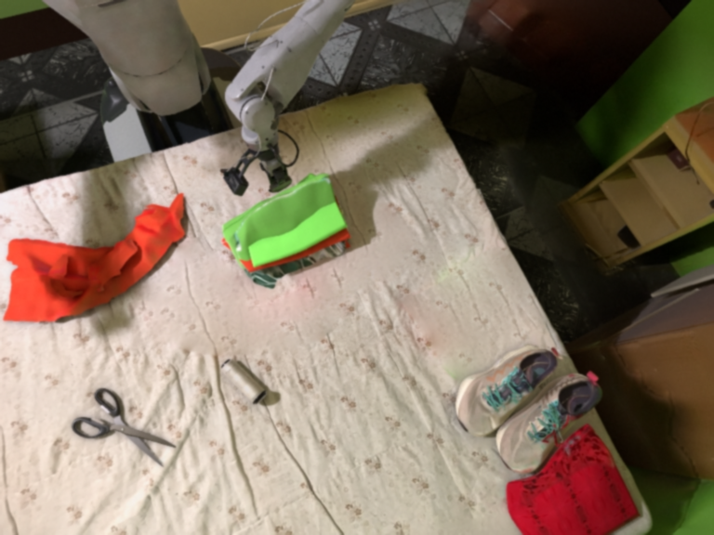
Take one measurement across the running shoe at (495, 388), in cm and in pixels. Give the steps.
Actual size ≈ 27.7 cm
Opposite edges: (460, 424), (537, 347)
Apparent size = √((537 − 460)² + (424 − 347)²) = 109 px
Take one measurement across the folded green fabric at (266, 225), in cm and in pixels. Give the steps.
Actual size ≈ 30.0 cm
Opposite edges: (230, 249), (330, 183)
Apparent size = √((330 − 230)² + (249 − 183)²) = 120 px
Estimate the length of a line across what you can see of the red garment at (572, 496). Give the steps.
Actual size ≈ 26.7 cm
Opposite edges: (520, 531), (617, 467)
Apparent size = √((617 − 520)² + (531 − 467)²) = 116 px
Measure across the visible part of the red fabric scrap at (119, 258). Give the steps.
Actual size ≈ 13.5 cm
Opposite edges: (91, 280), (136, 246)
Apparent size = √((136 − 91)² + (280 − 246)²) = 56 px
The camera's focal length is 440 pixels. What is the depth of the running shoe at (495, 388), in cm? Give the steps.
Depth = focal length × actual size / apparent size = 440 × 27.7 / 109 = 111.8 cm
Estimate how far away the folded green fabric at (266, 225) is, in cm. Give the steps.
Depth = focal length × actual size / apparent size = 440 × 30.0 / 120 = 110.0 cm
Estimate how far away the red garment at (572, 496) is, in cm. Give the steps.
Depth = focal length × actual size / apparent size = 440 × 26.7 / 116 = 101.3 cm
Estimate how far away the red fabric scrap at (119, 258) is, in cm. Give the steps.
Depth = focal length × actual size / apparent size = 440 × 13.5 / 56 = 106.1 cm
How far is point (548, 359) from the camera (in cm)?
110.3
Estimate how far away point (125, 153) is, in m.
1.650
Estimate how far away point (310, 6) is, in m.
0.886
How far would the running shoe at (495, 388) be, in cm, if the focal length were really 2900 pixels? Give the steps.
Depth = focal length × actual size / apparent size = 2900 × 27.7 / 109 = 737.0 cm
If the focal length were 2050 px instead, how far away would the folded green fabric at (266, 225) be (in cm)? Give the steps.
Depth = focal length × actual size / apparent size = 2050 × 30.0 / 120 = 512.5 cm
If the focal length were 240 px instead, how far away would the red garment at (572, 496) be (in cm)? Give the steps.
Depth = focal length × actual size / apparent size = 240 × 26.7 / 116 = 55.2 cm
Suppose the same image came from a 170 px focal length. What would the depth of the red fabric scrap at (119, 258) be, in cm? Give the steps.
Depth = focal length × actual size / apparent size = 170 × 13.5 / 56 = 41.0 cm
